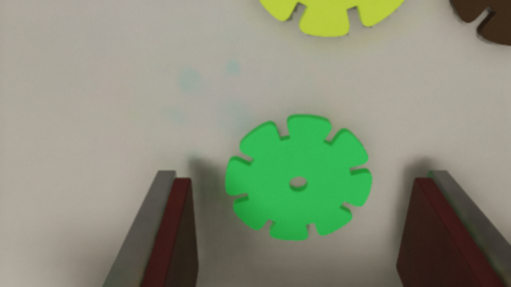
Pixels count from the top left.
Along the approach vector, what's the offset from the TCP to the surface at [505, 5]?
13 mm.
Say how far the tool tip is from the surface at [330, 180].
15 mm.
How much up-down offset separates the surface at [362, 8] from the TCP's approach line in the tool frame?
Up: 40 mm.
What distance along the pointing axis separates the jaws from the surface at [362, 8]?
13 mm.
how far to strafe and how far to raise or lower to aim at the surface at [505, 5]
Right: 37 mm, up: 40 mm.
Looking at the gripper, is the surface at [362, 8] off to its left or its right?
Right.
